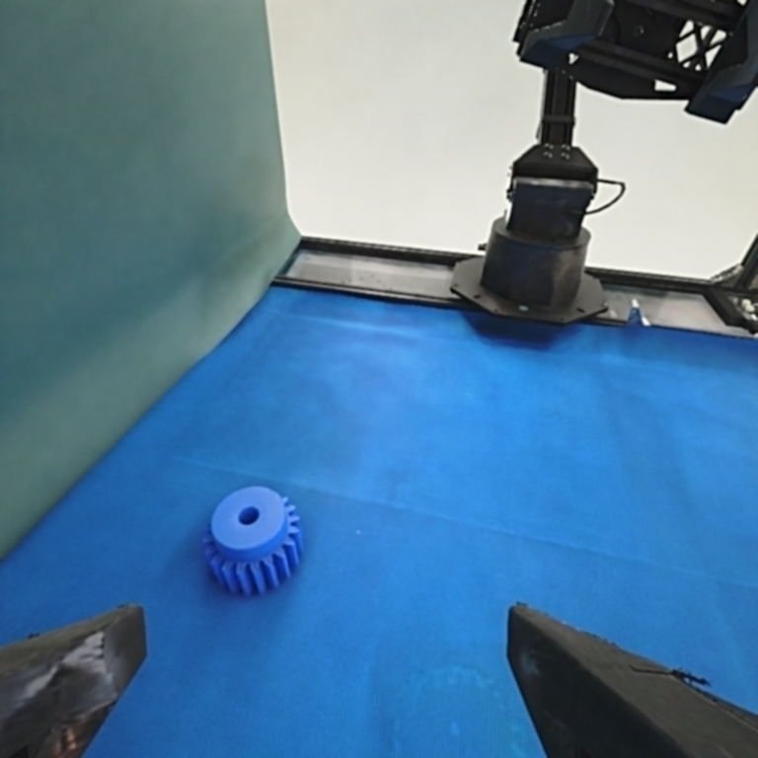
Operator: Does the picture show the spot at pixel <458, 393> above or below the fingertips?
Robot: above
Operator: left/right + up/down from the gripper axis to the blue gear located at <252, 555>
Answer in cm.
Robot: 7.2 cm left, 9.8 cm down
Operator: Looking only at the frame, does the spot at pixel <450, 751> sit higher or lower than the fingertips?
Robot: lower
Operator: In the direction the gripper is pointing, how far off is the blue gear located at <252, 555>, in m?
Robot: around 0.176 m
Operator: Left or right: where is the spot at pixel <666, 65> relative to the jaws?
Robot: right
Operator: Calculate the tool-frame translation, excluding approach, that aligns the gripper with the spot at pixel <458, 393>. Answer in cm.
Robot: 9.8 cm right, 3.4 cm down
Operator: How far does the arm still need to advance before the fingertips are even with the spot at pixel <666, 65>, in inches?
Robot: around 8.5 in
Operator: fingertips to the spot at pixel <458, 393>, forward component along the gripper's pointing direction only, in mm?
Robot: around 382 mm
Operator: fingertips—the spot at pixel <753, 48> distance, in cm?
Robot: around 31.7 cm
